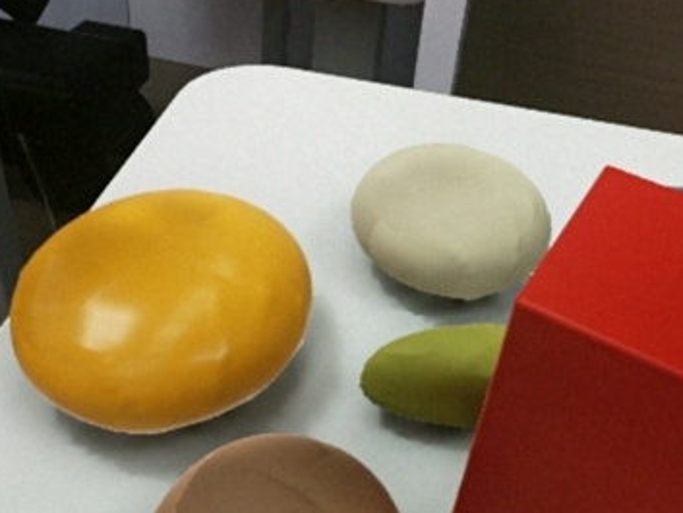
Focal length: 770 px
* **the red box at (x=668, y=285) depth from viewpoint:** 11.5 cm
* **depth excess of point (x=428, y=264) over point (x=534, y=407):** 10.6 cm
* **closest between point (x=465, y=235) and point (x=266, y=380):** point (x=266, y=380)
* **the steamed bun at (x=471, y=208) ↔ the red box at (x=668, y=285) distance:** 11.4 cm
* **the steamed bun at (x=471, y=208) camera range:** 22.7 cm
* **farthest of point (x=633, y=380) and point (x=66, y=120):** point (x=66, y=120)
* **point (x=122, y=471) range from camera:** 19.1 cm
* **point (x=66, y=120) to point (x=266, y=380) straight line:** 120.1 cm
